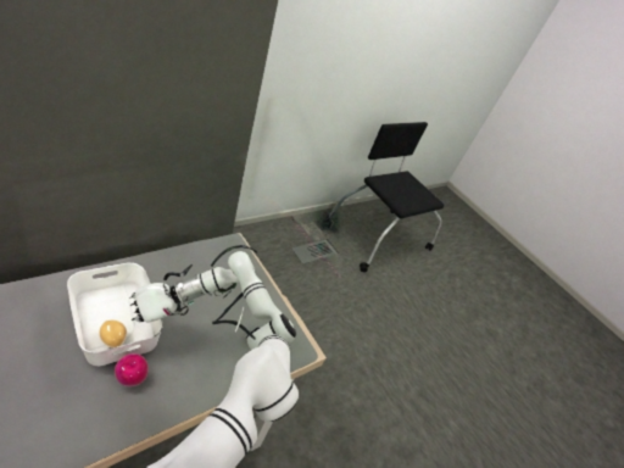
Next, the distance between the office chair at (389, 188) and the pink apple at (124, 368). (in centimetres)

211

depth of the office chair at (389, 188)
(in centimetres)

274

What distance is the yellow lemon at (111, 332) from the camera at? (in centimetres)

108

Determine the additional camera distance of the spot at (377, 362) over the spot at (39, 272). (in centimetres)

83

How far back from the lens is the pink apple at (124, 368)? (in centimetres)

101

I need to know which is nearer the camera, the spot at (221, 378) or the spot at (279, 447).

spot at (221, 378)

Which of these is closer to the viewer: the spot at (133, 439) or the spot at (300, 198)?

spot at (133, 439)

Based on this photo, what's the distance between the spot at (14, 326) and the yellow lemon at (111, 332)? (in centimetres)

27

